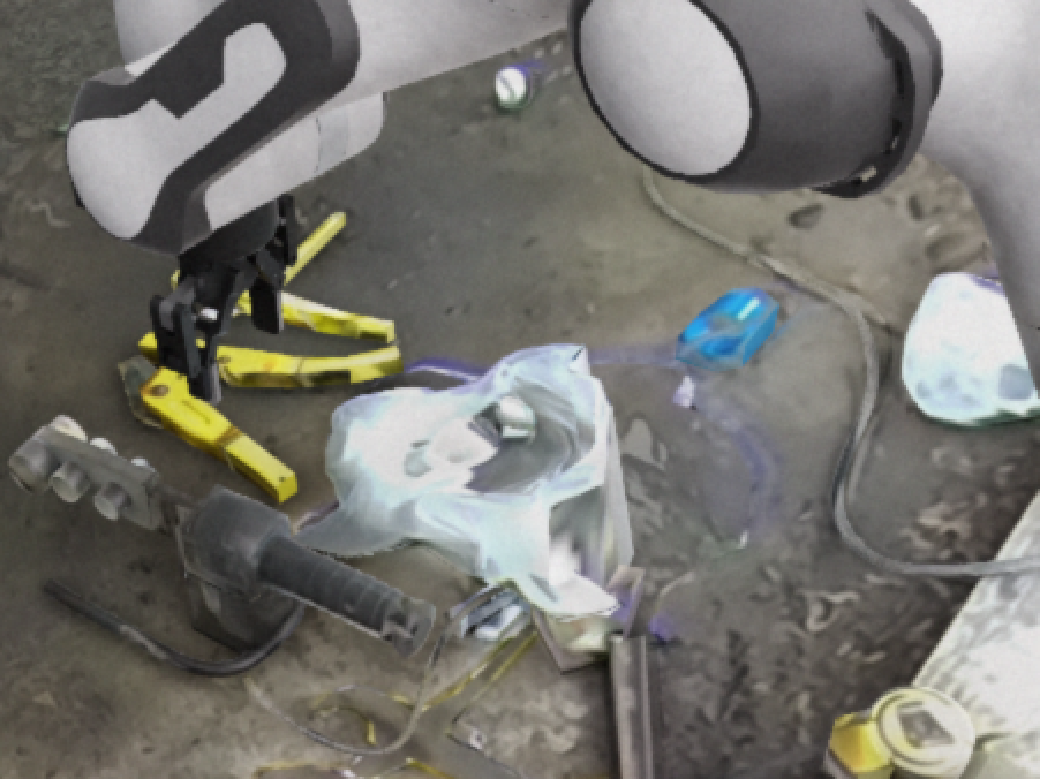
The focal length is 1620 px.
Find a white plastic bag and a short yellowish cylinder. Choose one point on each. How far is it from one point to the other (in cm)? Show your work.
White plastic bag: at (441, 462), depth ≈ 125.0 cm
Short yellowish cylinder: at (863, 745), depth ≈ 98.7 cm
Offset across the image ≈ 29.1 cm
Depth offset = 125.0 - 98.7 = 26.3 cm
Distance = sqrt(offset across the image^2 + depth offset^2) = sqrt(29.1^2 + 26.3^2) = 39.2 cm
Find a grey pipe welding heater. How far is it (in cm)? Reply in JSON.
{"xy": [231, 609], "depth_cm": 114.7}
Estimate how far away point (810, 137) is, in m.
0.488
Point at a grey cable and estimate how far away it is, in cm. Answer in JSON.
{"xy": [697, 231], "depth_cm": 141.9}
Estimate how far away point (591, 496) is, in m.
1.066
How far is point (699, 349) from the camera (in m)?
1.308
